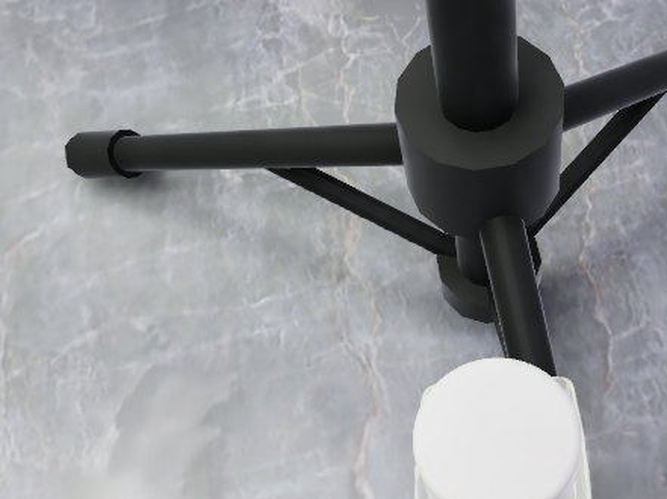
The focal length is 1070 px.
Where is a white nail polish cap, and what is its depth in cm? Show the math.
Location: (498, 496)
Endpoints: (426, 490), (581, 430)
Size in pixels = sqrt((581 - 426)**2 + (490 - 430)**2) = 166 px
Actual size ~ 1.5 cm
Distance = focal length * actual size / size in pixels = 1070 * 1.5 / 166 = 9.7 cm
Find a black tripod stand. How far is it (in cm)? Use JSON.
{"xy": [456, 91], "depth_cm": 16.1}
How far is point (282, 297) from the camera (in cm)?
24.2
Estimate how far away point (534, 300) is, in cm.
18.3
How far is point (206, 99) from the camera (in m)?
0.265
